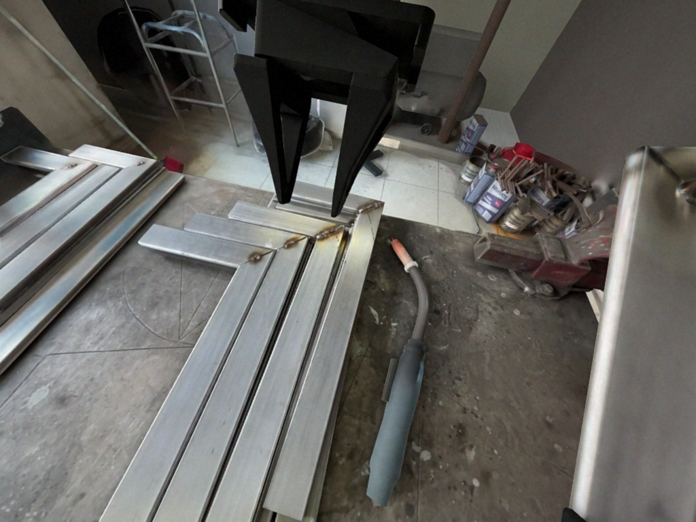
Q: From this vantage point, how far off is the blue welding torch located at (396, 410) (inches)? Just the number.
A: 10.5
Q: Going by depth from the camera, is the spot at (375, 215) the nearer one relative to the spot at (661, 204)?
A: no
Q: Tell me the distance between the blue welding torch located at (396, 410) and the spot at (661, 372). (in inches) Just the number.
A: 8.7
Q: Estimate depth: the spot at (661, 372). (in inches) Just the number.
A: 4.0
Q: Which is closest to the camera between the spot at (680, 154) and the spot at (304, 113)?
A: spot at (680, 154)
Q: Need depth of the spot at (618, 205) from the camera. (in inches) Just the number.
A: 4.3
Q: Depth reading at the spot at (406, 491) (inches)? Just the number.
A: 10.0
